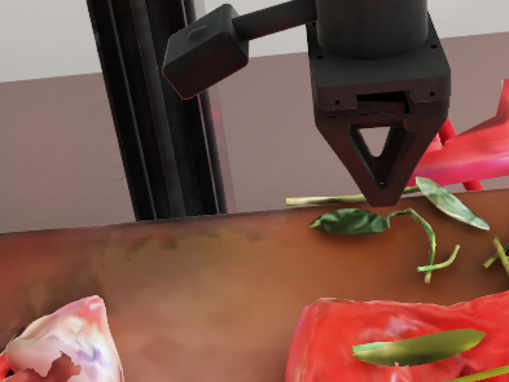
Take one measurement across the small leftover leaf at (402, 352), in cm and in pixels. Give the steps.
Real size ≈ 6.1 cm
Edge pixels: (359, 359), (481, 340)
Size in the image = √((481 − 359)² + (359 − 340)²) = 123 px
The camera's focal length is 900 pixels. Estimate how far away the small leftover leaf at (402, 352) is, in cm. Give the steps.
Distance = focal length × real size ÷ size in the image = 900 × 6.1 ÷ 123 = 44.6 cm
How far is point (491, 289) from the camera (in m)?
0.54
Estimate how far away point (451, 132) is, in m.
1.43
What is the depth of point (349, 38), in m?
0.45
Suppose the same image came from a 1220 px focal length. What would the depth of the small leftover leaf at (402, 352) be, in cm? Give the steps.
Distance = focal length × real size ÷ size in the image = 1220 × 6.1 ÷ 123 = 60.5 cm
